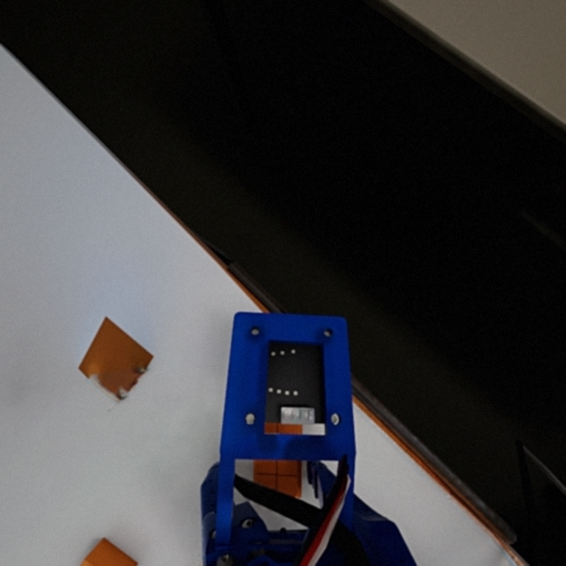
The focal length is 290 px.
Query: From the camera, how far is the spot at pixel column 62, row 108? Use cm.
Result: I'd estimate 25.0 cm.
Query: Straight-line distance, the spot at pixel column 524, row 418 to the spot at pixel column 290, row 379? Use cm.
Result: About 110.0 cm, straight-line.
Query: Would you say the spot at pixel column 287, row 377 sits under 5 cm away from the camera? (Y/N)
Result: N
